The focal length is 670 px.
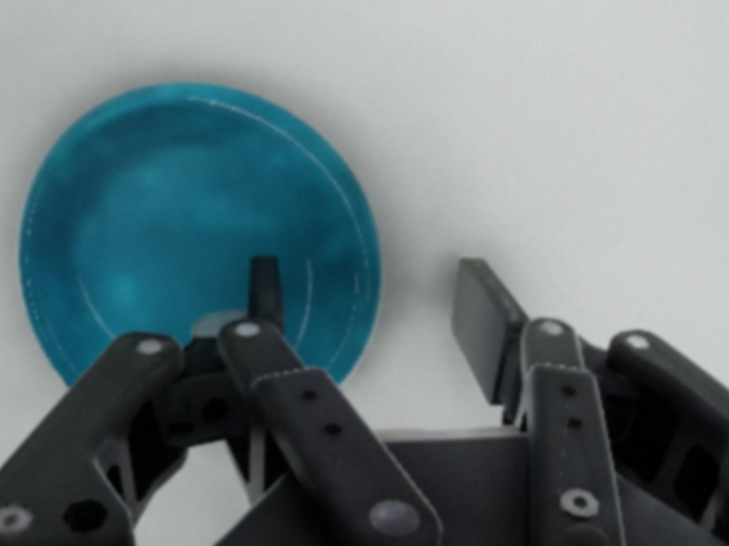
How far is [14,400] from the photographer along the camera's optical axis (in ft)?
0.612

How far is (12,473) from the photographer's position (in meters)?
0.080

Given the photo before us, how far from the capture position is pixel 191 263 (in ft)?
0.561

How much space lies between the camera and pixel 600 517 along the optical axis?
79 millimetres

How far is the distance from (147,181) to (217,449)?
0.090 m

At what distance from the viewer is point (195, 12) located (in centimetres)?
14.7

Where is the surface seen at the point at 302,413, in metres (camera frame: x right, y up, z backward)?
(-0.009, -0.020, -0.093)

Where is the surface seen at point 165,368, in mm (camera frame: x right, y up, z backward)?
(-34, -17, -111)

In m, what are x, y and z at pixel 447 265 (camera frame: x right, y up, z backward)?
(0.023, 0.002, -0.182)

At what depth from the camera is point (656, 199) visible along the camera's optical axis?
18.0 cm

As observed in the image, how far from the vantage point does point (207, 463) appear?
20.3cm

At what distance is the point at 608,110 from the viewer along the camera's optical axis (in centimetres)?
16.8

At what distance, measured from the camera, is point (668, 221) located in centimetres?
18.3

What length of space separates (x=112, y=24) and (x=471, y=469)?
128 millimetres

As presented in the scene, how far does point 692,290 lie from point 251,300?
13.9 cm

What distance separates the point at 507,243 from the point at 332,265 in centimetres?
4.9

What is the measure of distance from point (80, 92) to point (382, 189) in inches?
3.17
